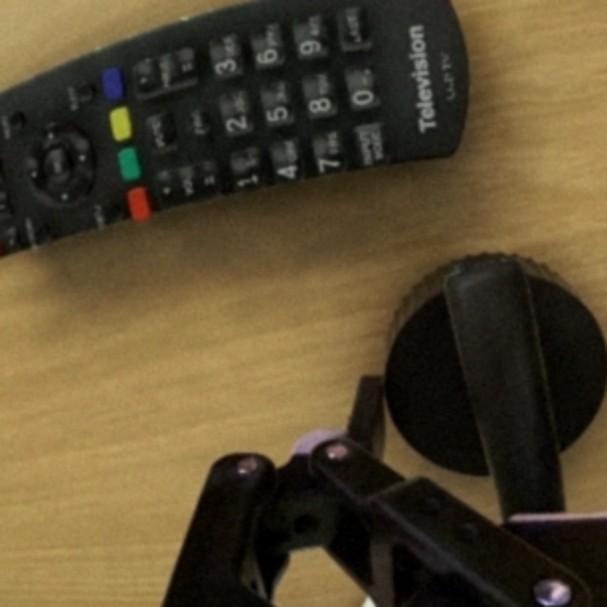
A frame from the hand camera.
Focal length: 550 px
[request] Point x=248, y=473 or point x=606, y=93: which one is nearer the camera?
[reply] point x=248, y=473
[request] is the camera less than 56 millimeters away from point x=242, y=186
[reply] no
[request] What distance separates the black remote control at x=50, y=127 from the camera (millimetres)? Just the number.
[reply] 141
